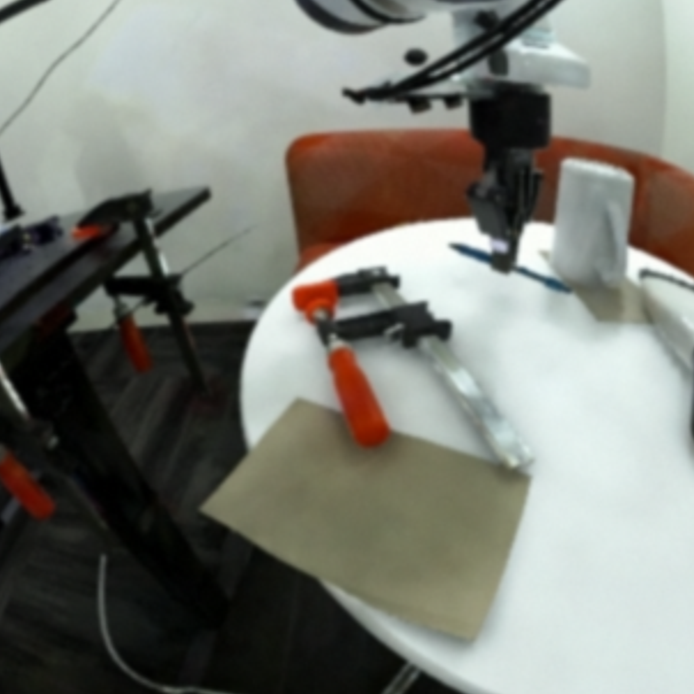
Euclidean distance the brown paper located at [380, 518] to the bar clamp located at [359, 391]: 8 cm
Euclidean distance the white mug located at [596, 265] to the point at [463, 460]: 29 cm
Euclidean distance the point at [679, 417] to the point at [141, 242]: 49 cm
Euclidean distance the point at [178, 329] to the point at [134, 40]: 141 cm
Euclidean distance the point at [263, 559] to the point at [37, 453]: 81 cm
the brown paper located at [380, 518] distance from lens: 21 cm
